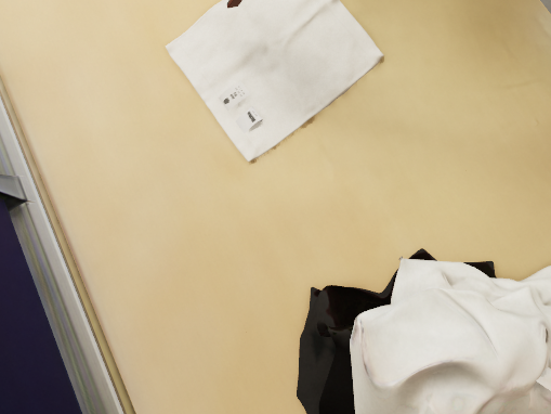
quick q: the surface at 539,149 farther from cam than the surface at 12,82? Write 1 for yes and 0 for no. 0
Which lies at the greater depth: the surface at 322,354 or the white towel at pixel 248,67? The white towel at pixel 248,67.
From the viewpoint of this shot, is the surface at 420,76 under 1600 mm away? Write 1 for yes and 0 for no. 1
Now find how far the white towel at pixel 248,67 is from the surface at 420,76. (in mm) Roughly 306 mm.
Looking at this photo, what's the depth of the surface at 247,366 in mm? Roughly 1021 mm.
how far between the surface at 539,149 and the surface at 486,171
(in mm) Roughly 88 mm.
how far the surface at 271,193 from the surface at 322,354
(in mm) Roughly 286 mm.
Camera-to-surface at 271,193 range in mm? Roughly 1089 mm.
